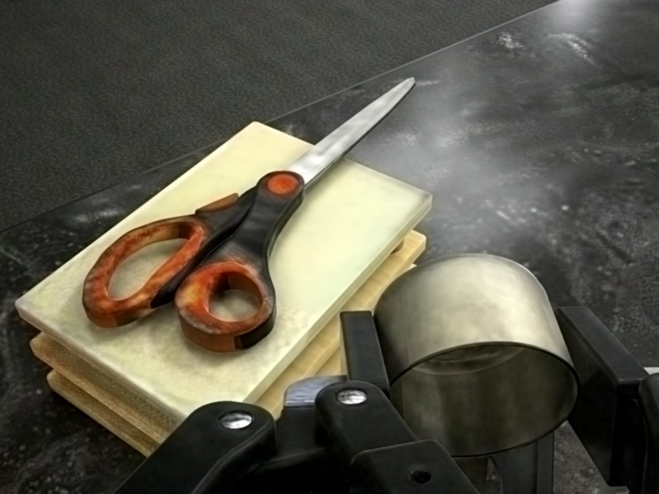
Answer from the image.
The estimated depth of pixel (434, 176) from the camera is 45.7cm.
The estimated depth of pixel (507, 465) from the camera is 19.3cm.
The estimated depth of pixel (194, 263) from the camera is 30.9cm.
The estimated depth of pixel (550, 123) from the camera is 49.6cm.
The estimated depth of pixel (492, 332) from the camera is 14.1cm.
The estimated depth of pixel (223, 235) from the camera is 32.1cm.
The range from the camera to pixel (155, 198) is 35.4cm.
